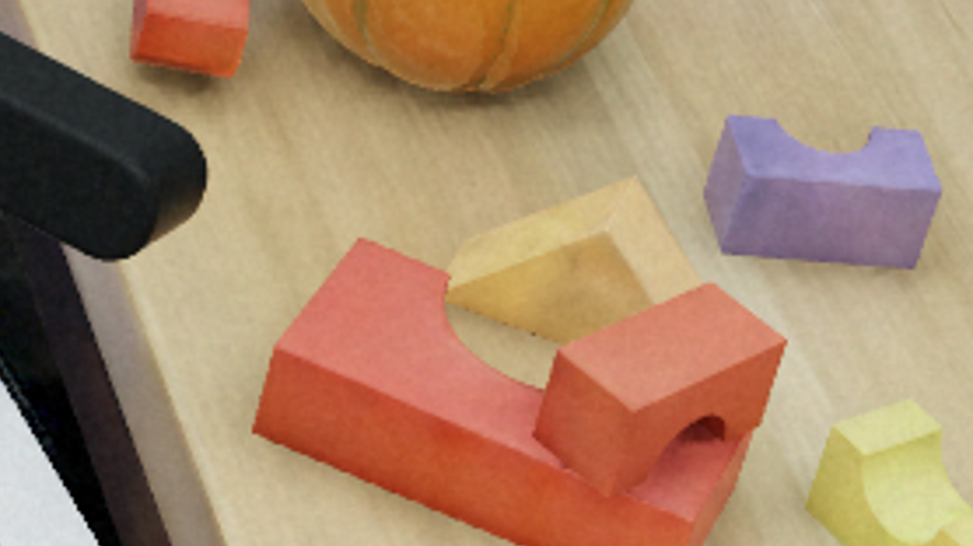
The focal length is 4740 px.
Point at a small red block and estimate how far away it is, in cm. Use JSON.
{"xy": [610, 432], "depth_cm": 152.4}
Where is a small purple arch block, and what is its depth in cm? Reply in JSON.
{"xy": [827, 218], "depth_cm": 173.4}
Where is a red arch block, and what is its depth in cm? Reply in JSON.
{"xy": [376, 348], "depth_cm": 156.3}
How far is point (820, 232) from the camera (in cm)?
173.7
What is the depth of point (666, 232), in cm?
166.7
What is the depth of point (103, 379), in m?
1.692
